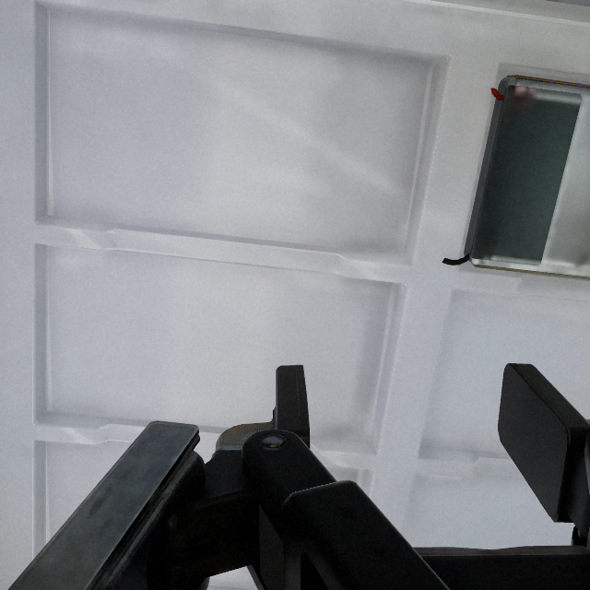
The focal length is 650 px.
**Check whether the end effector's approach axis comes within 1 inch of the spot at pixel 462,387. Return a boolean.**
False

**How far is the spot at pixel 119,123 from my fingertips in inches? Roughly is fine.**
5 inches.

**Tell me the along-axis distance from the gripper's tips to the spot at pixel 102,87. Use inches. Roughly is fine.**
3 inches.

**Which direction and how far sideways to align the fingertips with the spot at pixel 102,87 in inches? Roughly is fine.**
3 inches left.

